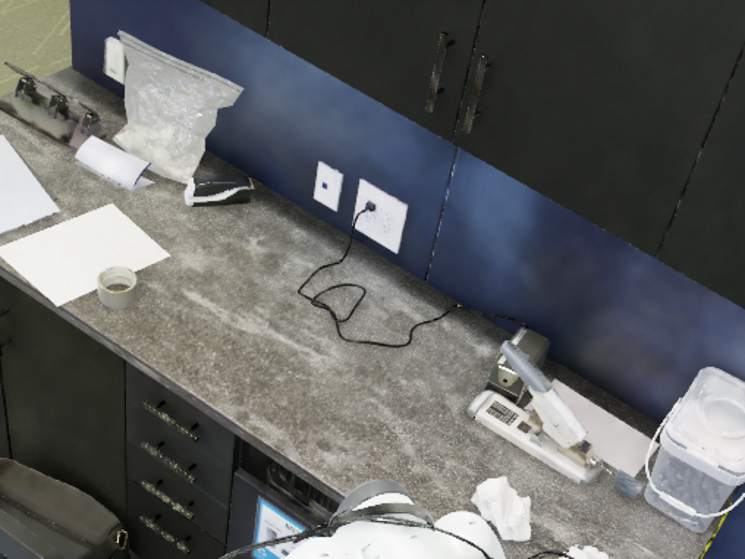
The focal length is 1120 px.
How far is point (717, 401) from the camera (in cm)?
230.5
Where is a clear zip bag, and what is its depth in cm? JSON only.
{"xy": [172, 143], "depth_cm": 270.2}
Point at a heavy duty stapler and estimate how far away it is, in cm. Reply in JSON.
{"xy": [577, 462], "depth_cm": 238.5}
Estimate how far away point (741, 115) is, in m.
1.70
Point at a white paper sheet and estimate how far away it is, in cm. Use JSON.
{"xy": [50, 260], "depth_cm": 246.9}
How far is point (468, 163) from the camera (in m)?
2.45
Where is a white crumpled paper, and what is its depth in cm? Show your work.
Pixel: (514, 506)
Opposite edges: (483, 482), (530, 533)
Size in the image = sqrt((530 - 483)^2 + (533 - 482)^2) = 69 px
Real size ≈ 13.8 cm
Distance from the camera = focal length * real size / size in the image = 1120 * 13.8 / 69 = 224.0 cm
